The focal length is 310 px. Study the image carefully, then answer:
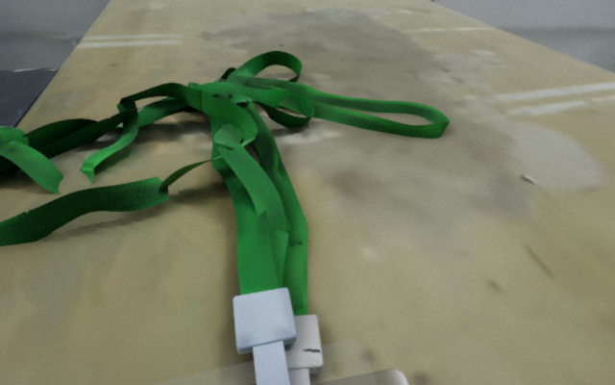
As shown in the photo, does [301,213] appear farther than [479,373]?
Yes

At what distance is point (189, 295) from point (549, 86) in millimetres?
399

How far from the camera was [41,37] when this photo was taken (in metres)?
0.761

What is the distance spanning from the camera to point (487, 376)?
114 mm

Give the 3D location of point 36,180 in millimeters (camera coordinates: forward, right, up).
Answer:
(171, -148, 7)

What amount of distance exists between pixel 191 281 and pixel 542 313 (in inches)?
5.96

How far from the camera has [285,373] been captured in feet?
0.332

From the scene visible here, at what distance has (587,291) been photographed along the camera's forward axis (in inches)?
5.67

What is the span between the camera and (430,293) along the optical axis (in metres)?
0.139

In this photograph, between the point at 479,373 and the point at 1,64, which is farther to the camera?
the point at 1,64

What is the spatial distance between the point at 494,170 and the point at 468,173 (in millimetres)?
20

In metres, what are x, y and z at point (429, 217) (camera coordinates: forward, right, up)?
(0.175, 0.068, -0.014)

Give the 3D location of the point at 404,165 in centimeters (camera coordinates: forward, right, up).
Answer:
(21.1, 6.5, 1.8)

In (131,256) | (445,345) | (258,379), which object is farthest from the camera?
(131,256)

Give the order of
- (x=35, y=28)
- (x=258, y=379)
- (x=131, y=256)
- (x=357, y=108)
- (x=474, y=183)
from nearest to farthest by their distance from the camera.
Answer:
1. (x=258, y=379)
2. (x=131, y=256)
3. (x=474, y=183)
4. (x=357, y=108)
5. (x=35, y=28)

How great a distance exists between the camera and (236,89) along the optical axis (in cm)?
24.0

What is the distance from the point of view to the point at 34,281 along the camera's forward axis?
0.436ft

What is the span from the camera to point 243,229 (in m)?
0.144

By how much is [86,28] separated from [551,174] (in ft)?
3.230

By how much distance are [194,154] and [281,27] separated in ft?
1.062

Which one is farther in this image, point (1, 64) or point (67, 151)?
point (1, 64)

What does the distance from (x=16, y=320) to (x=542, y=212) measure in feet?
0.849

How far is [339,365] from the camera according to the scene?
115 millimetres
